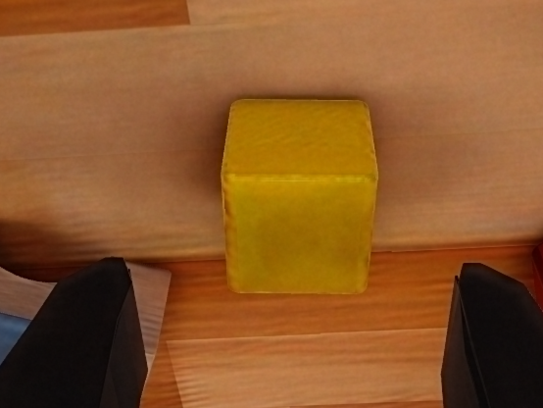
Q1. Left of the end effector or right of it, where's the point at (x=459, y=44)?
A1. right

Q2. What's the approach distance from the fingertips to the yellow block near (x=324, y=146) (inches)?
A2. ~1.2in

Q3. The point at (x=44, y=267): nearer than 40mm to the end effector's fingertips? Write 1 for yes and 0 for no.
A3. 0

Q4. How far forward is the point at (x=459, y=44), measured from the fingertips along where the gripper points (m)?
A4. ~0.049m

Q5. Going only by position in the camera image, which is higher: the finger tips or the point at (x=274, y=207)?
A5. the point at (x=274, y=207)

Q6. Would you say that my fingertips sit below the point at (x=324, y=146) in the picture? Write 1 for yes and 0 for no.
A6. 1

